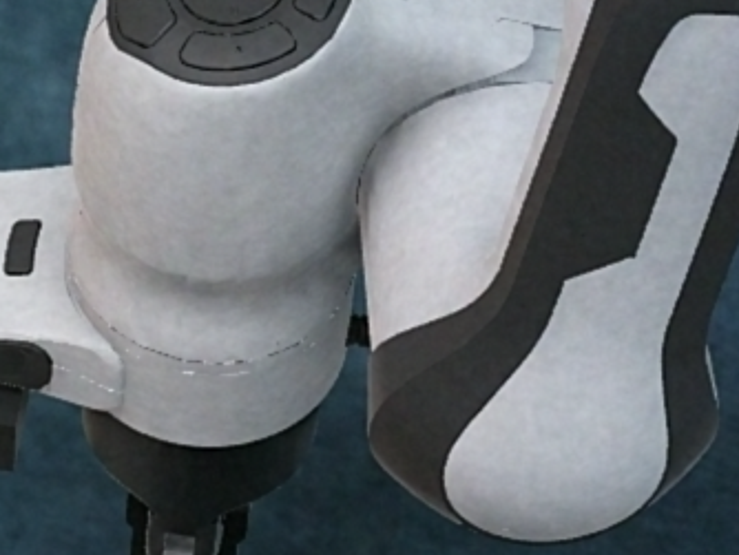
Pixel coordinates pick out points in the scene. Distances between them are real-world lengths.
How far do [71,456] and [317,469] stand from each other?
0.084 metres

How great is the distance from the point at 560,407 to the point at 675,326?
0.134 ft

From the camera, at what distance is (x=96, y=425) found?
184.8 cm

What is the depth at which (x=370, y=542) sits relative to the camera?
79.26 inches

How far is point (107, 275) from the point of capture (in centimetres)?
177.0

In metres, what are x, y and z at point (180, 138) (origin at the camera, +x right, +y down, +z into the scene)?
(-0.054, -0.040, 1.693)

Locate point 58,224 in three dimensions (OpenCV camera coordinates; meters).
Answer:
(-0.095, -0.016, 1.816)

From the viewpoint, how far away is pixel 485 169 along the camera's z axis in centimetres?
170.2

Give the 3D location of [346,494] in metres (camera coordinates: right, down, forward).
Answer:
(-0.008, 0.074, 2.024)

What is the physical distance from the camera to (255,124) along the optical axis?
1.687 meters

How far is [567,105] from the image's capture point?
1604mm

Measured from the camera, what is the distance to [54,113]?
6.911 feet

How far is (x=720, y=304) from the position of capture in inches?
81.99

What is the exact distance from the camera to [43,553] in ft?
6.561
